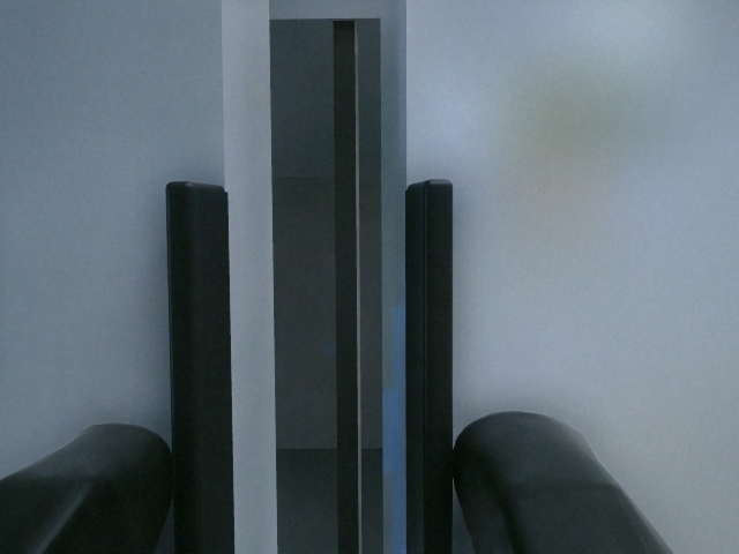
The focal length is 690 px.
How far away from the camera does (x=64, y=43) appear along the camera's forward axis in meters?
0.10

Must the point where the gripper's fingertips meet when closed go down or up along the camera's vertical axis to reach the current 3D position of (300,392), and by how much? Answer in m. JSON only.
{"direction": "down", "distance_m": 0.107}

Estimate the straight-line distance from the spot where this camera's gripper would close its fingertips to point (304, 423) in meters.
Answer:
0.70

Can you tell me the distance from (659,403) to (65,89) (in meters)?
0.10

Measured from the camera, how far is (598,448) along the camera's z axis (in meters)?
0.11

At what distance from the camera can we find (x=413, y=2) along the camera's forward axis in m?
0.10

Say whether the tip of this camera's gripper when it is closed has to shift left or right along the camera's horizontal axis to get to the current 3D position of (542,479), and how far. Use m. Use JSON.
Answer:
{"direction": "right", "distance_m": 0.025}

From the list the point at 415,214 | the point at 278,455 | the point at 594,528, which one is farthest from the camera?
the point at 278,455

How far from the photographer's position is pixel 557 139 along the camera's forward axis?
102 millimetres

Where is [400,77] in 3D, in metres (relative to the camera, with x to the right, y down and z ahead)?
(0.004, -0.029, 0.101)

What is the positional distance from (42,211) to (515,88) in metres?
0.07

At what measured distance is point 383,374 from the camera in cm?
11.6

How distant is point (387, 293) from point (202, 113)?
0.04m

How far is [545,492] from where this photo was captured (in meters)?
0.07

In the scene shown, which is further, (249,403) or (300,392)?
(300,392)

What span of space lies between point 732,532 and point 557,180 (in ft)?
0.21

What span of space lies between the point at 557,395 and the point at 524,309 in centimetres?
1.4

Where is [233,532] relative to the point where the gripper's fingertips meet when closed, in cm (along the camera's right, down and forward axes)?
(-1.2, 1.3, 0.2)

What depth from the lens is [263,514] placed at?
0.11 meters

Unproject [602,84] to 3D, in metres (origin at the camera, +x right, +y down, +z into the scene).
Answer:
(0.035, -0.029, 0.103)

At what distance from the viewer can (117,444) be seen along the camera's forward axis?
0.276 ft

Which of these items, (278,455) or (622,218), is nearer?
(622,218)

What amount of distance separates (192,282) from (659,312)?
0.232 feet

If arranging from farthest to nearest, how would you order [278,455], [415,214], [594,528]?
[278,455], [415,214], [594,528]

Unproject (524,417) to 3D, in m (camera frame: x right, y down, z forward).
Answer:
(0.020, 0.018, 0.089)

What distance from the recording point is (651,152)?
105 mm
